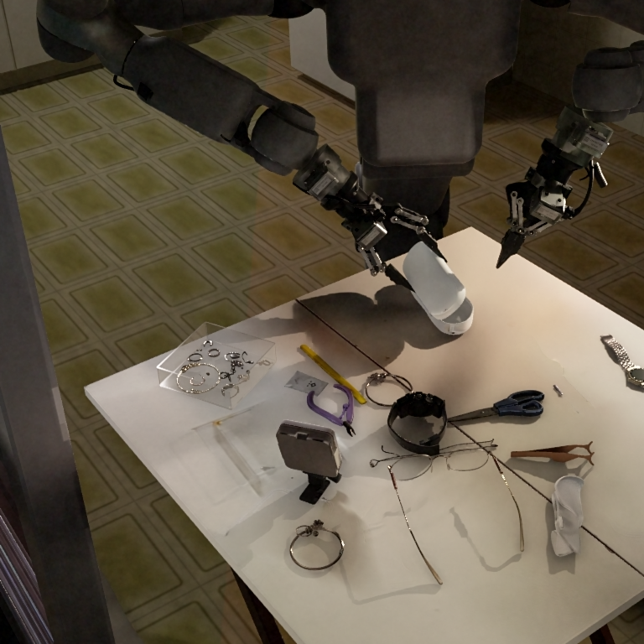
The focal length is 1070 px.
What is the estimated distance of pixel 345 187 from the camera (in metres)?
1.536

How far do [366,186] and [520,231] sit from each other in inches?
24.01

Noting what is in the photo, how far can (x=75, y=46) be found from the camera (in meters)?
1.543

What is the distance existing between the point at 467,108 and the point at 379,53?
18.1 cm

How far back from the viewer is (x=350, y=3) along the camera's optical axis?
1.618m

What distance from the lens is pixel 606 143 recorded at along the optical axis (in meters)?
1.412

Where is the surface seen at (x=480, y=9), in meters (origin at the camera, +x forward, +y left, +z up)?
(1.625, -0.241, 0.475)

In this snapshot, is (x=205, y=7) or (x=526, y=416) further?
(x=205, y=7)

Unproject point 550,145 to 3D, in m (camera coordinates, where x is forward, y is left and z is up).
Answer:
(1.487, -0.318, 0.246)

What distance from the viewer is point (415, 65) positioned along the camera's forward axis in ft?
5.500

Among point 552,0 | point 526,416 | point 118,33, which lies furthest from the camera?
point 552,0

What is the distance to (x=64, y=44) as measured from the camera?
1535mm

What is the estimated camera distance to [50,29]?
1.517m

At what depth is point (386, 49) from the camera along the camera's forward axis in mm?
1661

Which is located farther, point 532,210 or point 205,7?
point 205,7

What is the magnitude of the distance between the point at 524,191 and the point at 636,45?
252 millimetres

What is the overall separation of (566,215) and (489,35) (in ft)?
1.154
